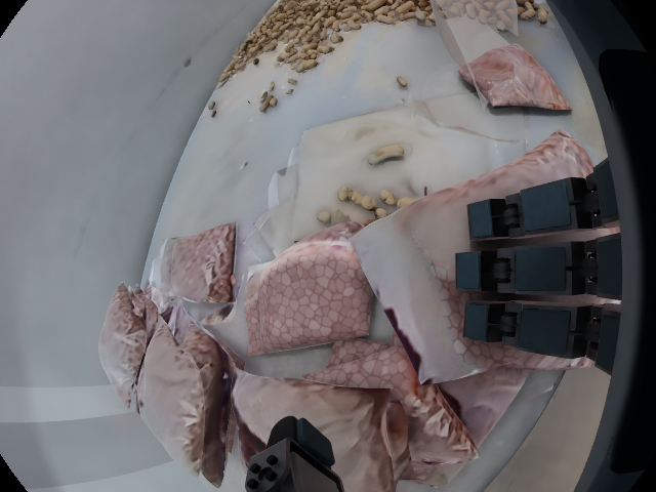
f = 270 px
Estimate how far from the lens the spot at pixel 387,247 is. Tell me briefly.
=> 0.241 m or so.
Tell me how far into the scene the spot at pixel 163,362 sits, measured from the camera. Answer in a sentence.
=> The camera is 0.297 m from the spot at pixel 163,362.
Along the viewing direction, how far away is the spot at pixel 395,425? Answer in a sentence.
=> I'd estimate 0.181 m.
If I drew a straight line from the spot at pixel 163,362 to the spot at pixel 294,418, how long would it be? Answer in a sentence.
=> That's roughly 0.301 m.
